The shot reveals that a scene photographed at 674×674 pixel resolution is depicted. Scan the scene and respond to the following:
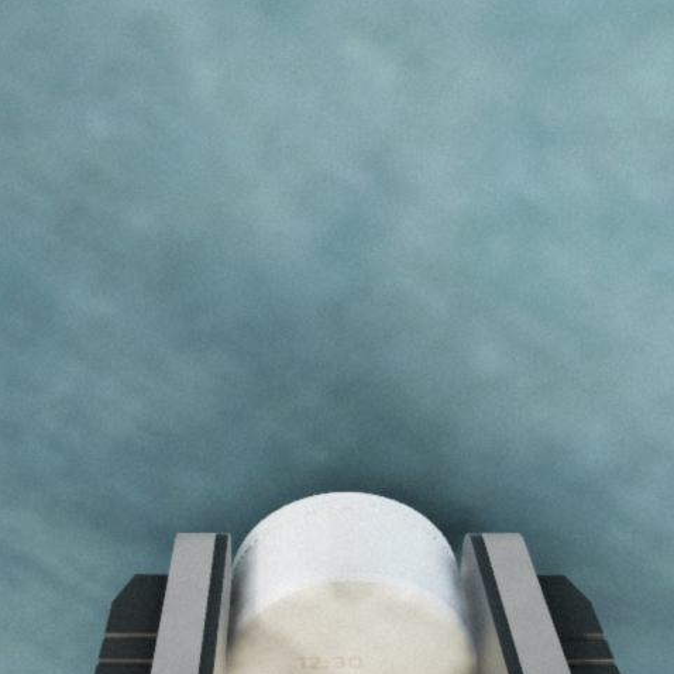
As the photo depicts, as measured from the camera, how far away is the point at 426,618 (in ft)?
0.401

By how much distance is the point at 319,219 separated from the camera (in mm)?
130

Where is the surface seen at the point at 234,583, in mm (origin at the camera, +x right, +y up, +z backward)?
(-13, -32, -133)

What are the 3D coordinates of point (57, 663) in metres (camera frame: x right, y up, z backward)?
(-0.045, -0.052, -0.162)

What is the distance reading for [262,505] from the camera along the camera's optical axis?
150 millimetres

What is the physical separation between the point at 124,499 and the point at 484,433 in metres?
0.053

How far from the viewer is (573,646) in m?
0.119

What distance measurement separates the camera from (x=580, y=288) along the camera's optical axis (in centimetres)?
13.6

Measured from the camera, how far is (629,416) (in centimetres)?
14.5

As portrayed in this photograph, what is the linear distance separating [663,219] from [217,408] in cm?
6.4

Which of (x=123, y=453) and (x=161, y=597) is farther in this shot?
(x=123, y=453)

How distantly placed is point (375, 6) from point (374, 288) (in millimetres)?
36

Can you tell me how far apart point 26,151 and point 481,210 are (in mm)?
58

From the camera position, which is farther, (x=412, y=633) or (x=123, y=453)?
(x=123, y=453)

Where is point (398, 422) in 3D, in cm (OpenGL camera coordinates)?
(0.9, -1.2, -14.4)

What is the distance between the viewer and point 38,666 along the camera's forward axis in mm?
162

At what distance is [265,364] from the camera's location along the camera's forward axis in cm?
13.9

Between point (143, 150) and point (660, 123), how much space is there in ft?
0.210

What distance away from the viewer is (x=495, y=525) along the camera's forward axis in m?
0.152

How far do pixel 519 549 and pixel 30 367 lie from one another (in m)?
0.069
